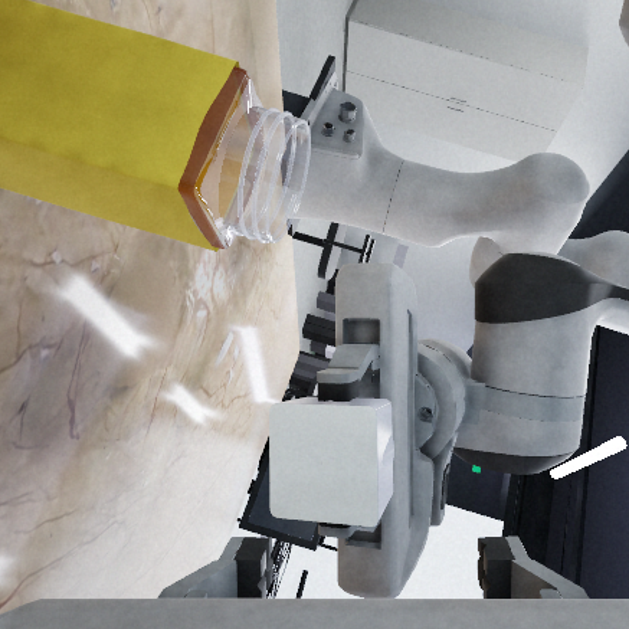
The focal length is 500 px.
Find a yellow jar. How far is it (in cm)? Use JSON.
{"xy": [157, 104], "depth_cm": 16.9}
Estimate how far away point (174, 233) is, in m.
0.203
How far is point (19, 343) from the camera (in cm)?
26.3
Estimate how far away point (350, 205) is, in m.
0.681
